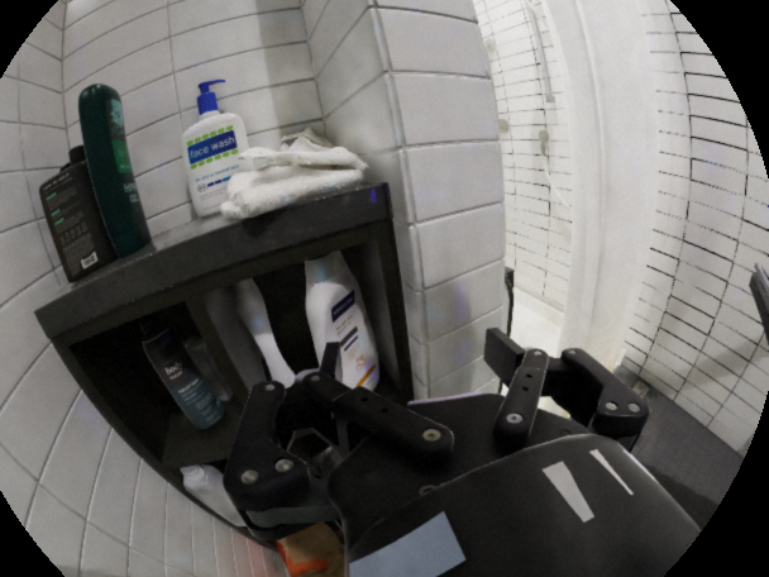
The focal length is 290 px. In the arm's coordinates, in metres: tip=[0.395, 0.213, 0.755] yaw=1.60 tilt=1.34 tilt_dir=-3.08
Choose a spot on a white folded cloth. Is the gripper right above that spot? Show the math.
White folded cloth: at (248, 189)
Going straight down, the gripper lands at: (427, 556)
Offset right in the image ~ -0.113 m
Offset up in the image ~ 0.121 m
Image right, in the arm's axes = (cos(yaw), sin(yaw)) = (cos(1.60), sin(1.60)) = (-0.029, 1.000)
Image up, in the arm's axes = (-sin(yaw), cos(yaw)) = (-1.000, -0.029)
Move = offset right * image right + offset up * image up = -0.113 * (-0.029, 1.000) + 0.121 * (-1.000, -0.029) = (-0.118, -0.117) m
Goal = tip + move = (0.395, 0.213) + (-0.118, -0.117) = (0.277, 0.096) m
Distance to move = sqrt((-0.118)**2 + (-0.117)**2) = 0.166 m
Lined up (within 0.02 m)? 0.166 >= 0.02, so no
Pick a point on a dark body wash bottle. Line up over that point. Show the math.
Dark body wash bottle: at (171, 358)
Going straight down, the gripper lands at: (427, 556)
Offset right in the image ~ -0.296 m
Offset up in the image ~ 0.115 m
Image right, in the arm's axes = (cos(yaw), sin(yaw)) = (cos(1.60), sin(1.60)) = (-0.029, 1.000)
Image up, in the arm's axes = (-sin(yaw), cos(yaw)) = (-1.000, -0.029)
Move = offset right * image right + offset up * image up = -0.296 * (-0.029, 1.000) + 0.115 * (-1.000, -0.029) = (-0.106, -0.299) m
Goal = tip + move = (0.395, 0.213) + (-0.106, -0.299) = (0.289, -0.086) m
Distance to move = sqrt((-0.106)**2 + (-0.299)**2) = 0.317 m
Lined up before moving (within 0.02 m)? 0.317 >= 0.02, so no
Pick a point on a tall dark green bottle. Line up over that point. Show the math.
Tall dark green bottle: at (116, 162)
Going straight down, the gripper lands at: (427, 556)
Offset right in the image ~ -0.282 m
Offset up in the image ~ 0.141 m
Image right, in the arm's axes = (cos(yaw), sin(yaw)) = (cos(1.60), sin(1.60)) = (-0.029, 1.000)
Image up, in the arm's axes = (-sin(yaw), cos(yaw)) = (-1.000, -0.029)
Move = offset right * image right + offset up * image up = -0.282 * (-0.029, 1.000) + 0.141 * (-1.000, -0.029) = (-0.133, -0.286) m
Goal = tip + move = (0.395, 0.213) + (-0.133, -0.286) = (0.262, -0.073) m
Distance to move = sqrt((-0.133)**2 + (-0.286)**2) = 0.315 m
Lined up before moving (within 0.02 m)? 0.315 >= 0.02, so no
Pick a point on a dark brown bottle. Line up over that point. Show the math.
Dark brown bottle: at (91, 248)
Going straight down, the gripper lands at: (427, 556)
Offset right in the image ~ -0.344 m
Offset up in the image ~ 0.111 m
Image right, in the arm's axes = (cos(yaw), sin(yaw)) = (cos(1.60), sin(1.60)) = (-0.029, 1.000)
Image up, in the arm's axes = (-sin(yaw), cos(yaw)) = (-1.000, -0.029)
Move = offset right * image right + offset up * image up = -0.344 * (-0.029, 1.000) + 0.111 * (-1.000, -0.029) = (-0.101, -0.347) m
Goal = tip + move = (0.395, 0.213) + (-0.101, -0.347) = (0.294, -0.134) m
Distance to move = sqrt((-0.101)**2 + (-0.347)**2) = 0.361 m
Lined up before moving (within 0.02 m)? 0.361 >= 0.02, so no
